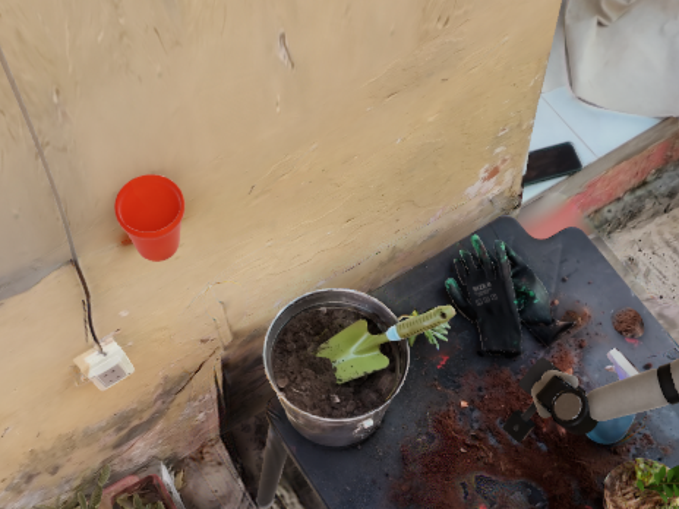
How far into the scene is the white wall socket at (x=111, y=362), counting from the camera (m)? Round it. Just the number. 2.5
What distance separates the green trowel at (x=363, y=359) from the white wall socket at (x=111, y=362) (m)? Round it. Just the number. 0.5
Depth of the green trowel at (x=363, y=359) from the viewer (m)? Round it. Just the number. 2.3
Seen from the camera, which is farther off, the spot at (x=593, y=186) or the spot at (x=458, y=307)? spot at (x=593, y=186)
